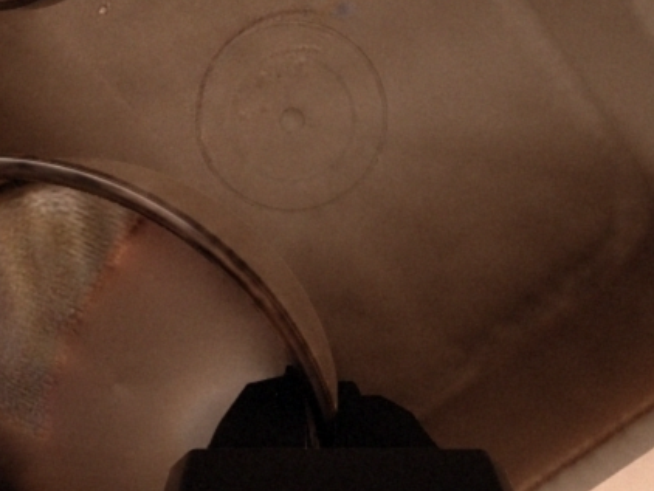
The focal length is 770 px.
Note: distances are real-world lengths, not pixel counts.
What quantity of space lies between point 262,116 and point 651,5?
4.53 inches

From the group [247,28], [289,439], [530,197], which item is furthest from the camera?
[530,197]

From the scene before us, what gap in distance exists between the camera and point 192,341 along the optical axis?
0.468ft

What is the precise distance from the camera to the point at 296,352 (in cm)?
10.8

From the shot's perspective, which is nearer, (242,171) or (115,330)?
(115,330)

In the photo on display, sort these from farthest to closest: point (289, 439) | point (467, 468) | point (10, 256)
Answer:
point (10, 256), point (289, 439), point (467, 468)

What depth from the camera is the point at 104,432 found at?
152 millimetres

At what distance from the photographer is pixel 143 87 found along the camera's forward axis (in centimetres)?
23.7

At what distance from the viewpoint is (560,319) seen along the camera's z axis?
26.2 cm

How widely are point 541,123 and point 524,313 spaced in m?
0.065

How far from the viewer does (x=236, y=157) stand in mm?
245

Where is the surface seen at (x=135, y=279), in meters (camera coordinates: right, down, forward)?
(-0.035, 0.006, 0.141)

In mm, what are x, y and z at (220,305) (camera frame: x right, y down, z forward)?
(-19, 11, 139)

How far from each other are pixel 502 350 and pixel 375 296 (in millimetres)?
49

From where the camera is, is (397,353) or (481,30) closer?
(481,30)

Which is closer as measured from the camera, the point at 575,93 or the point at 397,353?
the point at 575,93

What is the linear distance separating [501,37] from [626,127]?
0.151ft

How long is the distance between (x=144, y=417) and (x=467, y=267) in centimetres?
14.2

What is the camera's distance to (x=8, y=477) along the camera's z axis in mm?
158

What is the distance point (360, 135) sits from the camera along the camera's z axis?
0.246 m

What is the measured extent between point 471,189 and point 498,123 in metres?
0.022

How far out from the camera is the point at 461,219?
256mm

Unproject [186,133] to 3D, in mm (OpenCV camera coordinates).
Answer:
(-44, -35, 242)
